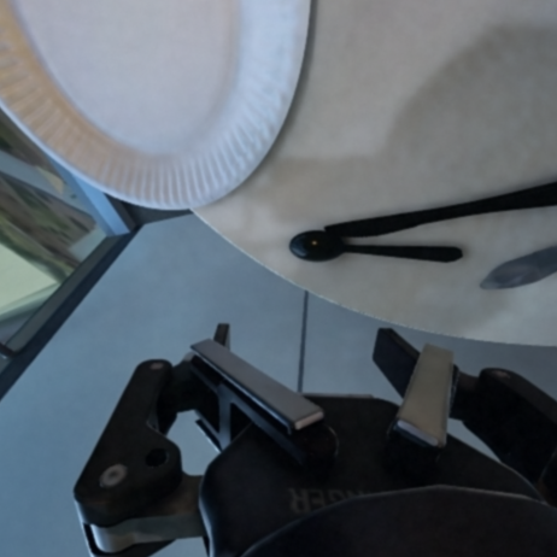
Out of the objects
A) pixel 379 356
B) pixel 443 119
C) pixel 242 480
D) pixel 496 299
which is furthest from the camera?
pixel 496 299

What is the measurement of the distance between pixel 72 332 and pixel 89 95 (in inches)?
41.16

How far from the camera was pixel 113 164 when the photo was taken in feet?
0.737

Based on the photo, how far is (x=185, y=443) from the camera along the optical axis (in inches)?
20.61

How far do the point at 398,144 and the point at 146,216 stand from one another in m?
1.625

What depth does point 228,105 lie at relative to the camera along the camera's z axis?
202 millimetres

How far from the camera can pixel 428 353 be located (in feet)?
0.357

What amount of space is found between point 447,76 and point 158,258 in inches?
48.17

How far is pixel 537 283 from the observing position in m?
0.277

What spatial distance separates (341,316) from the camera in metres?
0.717

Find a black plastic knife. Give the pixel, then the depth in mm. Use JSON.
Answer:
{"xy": [553, 194], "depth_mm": 221}

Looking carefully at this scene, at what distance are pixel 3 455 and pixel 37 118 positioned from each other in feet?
2.975

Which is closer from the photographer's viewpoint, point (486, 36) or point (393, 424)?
point (393, 424)

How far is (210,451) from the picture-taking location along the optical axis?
1.645 ft

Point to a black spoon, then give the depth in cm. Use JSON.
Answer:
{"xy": [317, 240], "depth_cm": 25.6}

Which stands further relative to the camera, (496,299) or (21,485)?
(21,485)

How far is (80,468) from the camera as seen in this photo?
51.5cm

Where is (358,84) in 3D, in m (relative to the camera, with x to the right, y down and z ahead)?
(0.046, -0.116, 0.193)

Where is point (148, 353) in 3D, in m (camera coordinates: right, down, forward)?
(-0.409, 0.242, 0.755)
